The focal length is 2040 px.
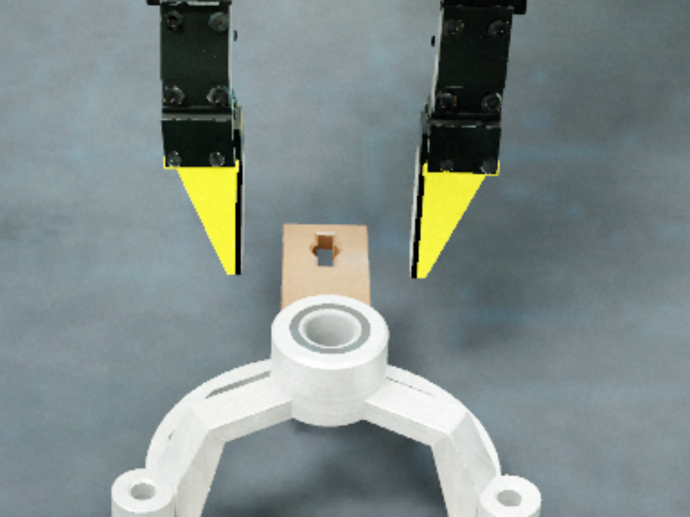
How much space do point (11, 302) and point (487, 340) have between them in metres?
0.147

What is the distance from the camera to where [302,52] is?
753 mm

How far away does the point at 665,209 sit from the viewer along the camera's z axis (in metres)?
0.681

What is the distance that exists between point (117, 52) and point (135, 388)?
0.190m

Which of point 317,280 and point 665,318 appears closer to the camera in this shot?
point 317,280

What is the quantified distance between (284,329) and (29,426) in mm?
101

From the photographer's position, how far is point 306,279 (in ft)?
1.851

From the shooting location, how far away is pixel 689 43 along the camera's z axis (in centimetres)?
77.0

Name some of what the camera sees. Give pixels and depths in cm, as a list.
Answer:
- housing (349,361): 51.1 cm

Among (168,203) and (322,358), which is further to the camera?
(168,203)

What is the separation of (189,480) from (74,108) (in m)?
0.235

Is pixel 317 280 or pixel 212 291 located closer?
pixel 317 280

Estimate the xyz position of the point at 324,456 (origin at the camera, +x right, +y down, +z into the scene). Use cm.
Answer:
(-0.6, 5.6, 57.6)

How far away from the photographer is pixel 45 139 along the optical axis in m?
0.700

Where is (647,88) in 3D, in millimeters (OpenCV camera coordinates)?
(110, -62, 742)

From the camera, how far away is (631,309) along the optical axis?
636 mm

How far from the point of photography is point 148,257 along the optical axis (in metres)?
0.648

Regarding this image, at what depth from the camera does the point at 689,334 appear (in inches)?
24.70
